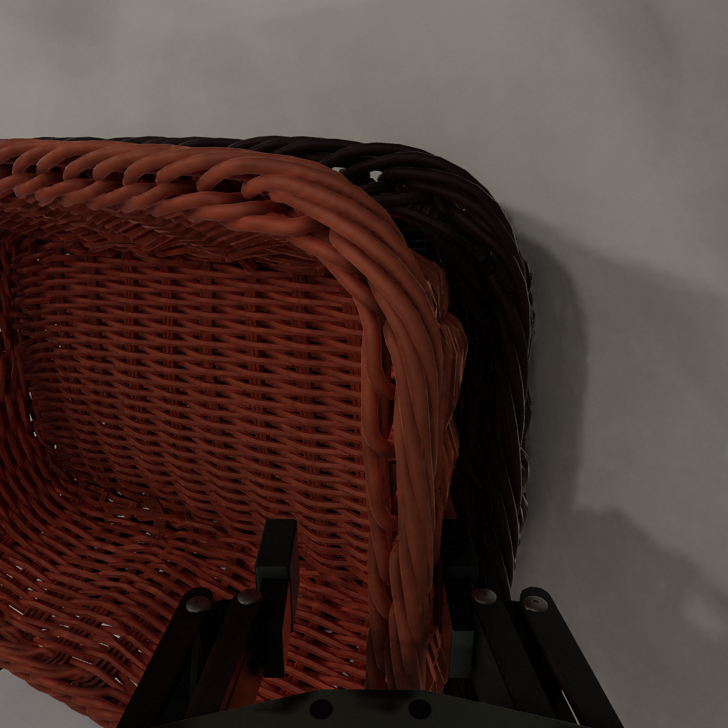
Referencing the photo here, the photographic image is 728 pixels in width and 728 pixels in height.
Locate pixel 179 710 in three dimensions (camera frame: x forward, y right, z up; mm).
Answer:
(132, -36, -67)

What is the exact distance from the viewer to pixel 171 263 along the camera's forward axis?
0.887ft

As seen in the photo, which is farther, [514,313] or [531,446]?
[531,446]

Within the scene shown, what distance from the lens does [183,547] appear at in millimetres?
304

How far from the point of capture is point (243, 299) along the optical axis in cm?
25.1

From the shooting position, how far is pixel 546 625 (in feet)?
0.432

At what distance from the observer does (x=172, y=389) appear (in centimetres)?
28.5

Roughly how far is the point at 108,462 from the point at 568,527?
0.720 ft

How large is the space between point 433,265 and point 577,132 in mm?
111

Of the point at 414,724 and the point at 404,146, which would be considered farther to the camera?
the point at 404,146

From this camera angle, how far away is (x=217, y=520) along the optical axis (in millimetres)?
307

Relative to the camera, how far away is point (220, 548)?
29.8 centimetres

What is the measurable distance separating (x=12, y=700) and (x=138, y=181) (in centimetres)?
50.3

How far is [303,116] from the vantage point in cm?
29.5

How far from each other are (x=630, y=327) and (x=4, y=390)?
0.291 meters

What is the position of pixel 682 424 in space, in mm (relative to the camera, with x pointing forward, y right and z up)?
(244, 114, -22)

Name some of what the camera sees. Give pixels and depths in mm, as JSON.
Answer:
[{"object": "orange basket", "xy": [229, 205], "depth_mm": 135}]

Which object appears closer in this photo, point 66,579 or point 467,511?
point 467,511
